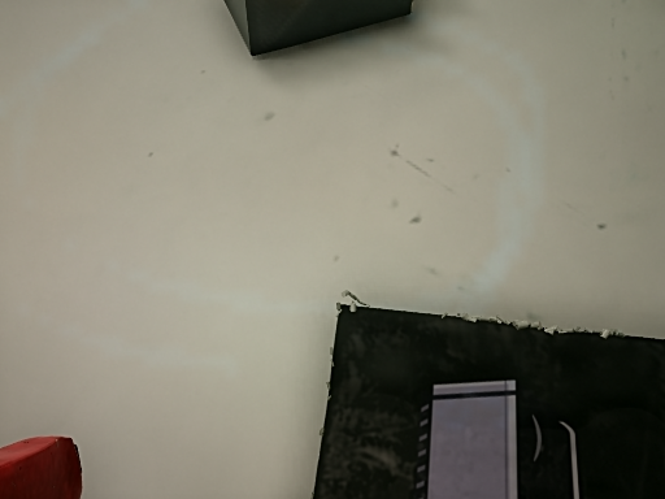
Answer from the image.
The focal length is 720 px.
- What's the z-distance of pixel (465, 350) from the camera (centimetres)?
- 11.3 centimetres.
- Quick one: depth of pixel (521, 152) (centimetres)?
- 17.2 centimetres.
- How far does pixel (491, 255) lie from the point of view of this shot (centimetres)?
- 15.5 centimetres.
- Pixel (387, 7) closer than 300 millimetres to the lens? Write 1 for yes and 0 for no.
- 1
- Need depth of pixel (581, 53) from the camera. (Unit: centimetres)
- 19.3 centimetres.
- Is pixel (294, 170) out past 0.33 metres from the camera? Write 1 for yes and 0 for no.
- 0
